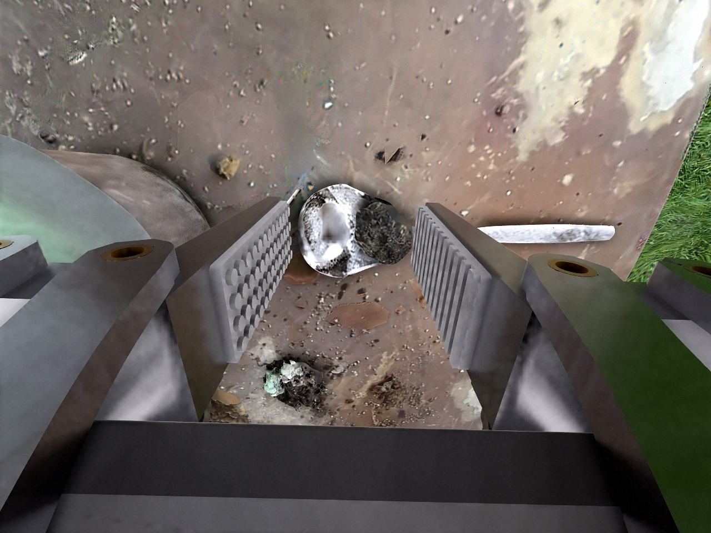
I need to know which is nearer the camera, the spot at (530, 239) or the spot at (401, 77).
When the spot at (530, 239) and the spot at (401, 77) are compared by distance to the camera, the closer is the spot at (401, 77).

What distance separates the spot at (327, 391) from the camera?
In camera coordinates, the spot at (327, 391) has a depth of 255 mm.

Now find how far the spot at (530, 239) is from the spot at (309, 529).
Between the spot at (309, 529) and the spot at (530, 239), the distance is 219 mm.

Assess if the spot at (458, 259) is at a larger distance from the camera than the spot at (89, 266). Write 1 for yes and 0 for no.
1

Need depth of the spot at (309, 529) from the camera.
The z-distance from the camera to the spot at (309, 529) is 17 mm.

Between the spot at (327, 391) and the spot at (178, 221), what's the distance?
The estimated distance from the spot at (178, 221) to the spot at (327, 391) is 179 mm.

